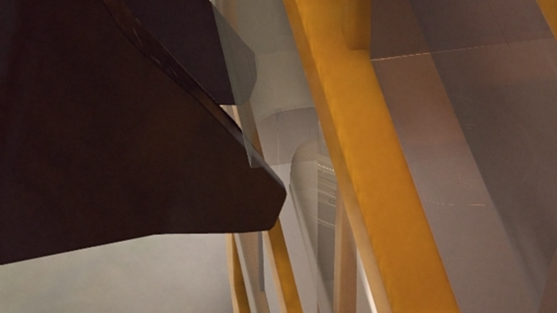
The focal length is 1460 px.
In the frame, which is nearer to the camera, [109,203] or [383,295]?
[383,295]

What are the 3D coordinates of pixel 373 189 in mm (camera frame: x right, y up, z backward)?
(14, -5, -222)

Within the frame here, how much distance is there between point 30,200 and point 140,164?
0.024 m

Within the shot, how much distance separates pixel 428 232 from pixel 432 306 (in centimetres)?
1.4

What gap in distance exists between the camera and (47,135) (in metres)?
0.277

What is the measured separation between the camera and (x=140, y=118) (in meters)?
0.289

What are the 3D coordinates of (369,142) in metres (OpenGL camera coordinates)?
(0.014, 0.002, -0.229)

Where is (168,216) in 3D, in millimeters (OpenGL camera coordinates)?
(-24, -13, -314)

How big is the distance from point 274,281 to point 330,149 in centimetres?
11.1

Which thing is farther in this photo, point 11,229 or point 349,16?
point 11,229

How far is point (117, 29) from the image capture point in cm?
26.9

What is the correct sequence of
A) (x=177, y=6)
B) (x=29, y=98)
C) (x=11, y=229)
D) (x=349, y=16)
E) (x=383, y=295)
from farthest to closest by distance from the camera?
1. (x=177, y=6)
2. (x=11, y=229)
3. (x=29, y=98)
4. (x=349, y=16)
5. (x=383, y=295)

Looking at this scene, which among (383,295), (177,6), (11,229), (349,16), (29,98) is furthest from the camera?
(177,6)

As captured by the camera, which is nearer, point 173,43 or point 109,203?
point 109,203

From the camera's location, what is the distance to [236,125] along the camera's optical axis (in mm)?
310

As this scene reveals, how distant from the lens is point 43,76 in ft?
0.874

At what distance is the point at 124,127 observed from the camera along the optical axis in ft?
0.944

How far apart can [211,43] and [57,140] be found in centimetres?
7.5

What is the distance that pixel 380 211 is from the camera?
21.8 cm

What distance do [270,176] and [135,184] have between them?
0.031 meters

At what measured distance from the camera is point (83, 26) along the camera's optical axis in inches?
10.38

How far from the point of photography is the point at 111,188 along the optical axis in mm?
298
